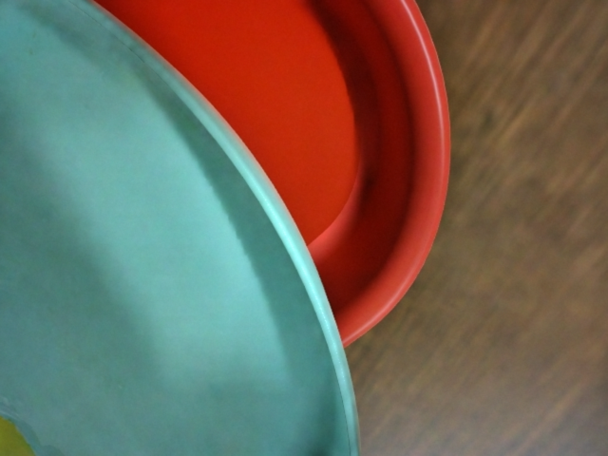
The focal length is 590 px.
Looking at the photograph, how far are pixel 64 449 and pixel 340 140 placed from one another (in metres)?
0.107

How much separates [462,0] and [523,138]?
28mm

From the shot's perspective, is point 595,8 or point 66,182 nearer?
point 595,8

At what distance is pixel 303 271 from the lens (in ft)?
0.288

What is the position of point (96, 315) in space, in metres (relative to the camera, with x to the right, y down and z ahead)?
(-0.046, 0.020, 0.132)

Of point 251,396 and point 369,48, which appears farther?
point 251,396

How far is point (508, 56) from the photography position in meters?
0.106

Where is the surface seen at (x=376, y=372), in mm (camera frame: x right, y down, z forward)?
(18, 35, 143)

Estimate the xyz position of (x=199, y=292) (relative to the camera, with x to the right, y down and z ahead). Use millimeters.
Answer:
(-21, 13, 120)

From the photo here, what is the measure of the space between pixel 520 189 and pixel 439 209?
2.4cm

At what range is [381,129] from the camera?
0.111 m

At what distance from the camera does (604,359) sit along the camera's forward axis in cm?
12.8

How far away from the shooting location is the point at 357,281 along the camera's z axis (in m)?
0.116

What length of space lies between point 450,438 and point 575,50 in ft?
0.312

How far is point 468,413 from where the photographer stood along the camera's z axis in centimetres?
14.3

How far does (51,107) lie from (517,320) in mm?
107

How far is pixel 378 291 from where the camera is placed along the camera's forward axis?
0.111m

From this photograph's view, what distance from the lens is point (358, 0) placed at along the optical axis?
0.091 metres

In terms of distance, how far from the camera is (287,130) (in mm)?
118

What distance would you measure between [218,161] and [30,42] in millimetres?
43
